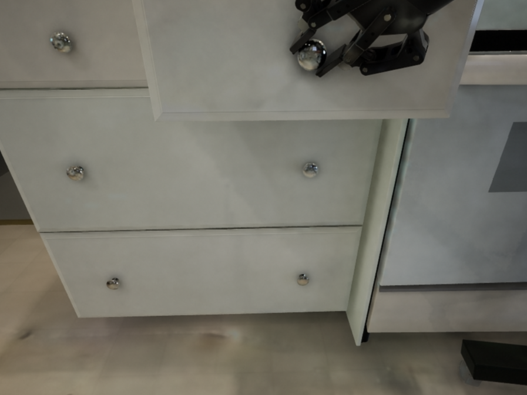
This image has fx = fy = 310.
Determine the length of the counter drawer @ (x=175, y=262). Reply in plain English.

Measured along its longest side, the counter drawer @ (x=175, y=262) is about 0.739 metres.

